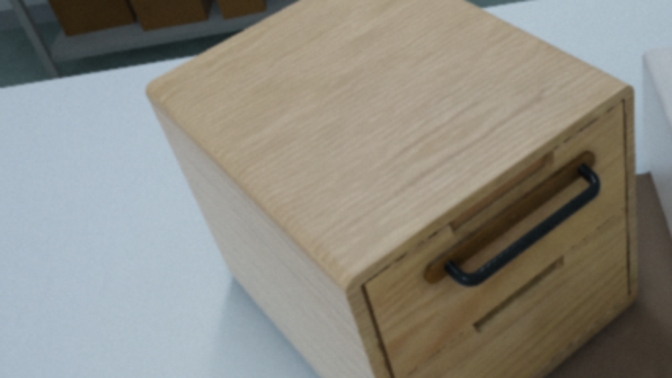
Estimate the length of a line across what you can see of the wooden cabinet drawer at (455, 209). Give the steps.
True size ≈ 50.7 cm
Edge pixels: (287, 8), (574, 351)
Size in pixels = √((574 − 287)² + (351 − 8)²) = 447 px
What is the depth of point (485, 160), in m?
0.786
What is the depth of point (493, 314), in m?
0.877
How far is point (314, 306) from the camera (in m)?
0.840
